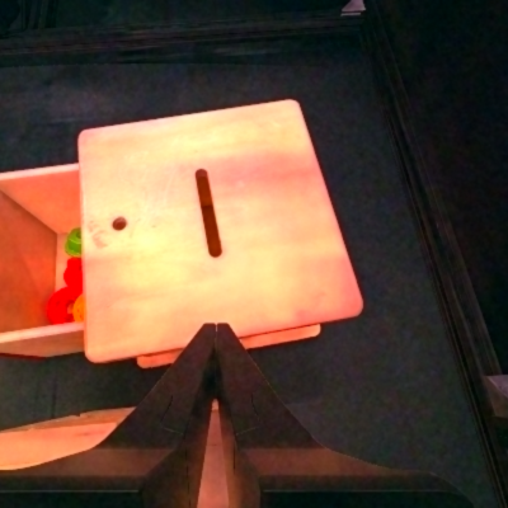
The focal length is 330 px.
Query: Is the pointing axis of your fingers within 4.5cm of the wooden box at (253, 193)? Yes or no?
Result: yes
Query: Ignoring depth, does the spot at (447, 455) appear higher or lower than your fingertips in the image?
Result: lower
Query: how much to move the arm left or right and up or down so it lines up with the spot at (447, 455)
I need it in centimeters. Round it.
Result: 17 right and 17 down
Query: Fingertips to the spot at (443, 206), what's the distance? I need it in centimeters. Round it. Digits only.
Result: 28
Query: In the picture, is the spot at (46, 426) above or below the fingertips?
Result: below
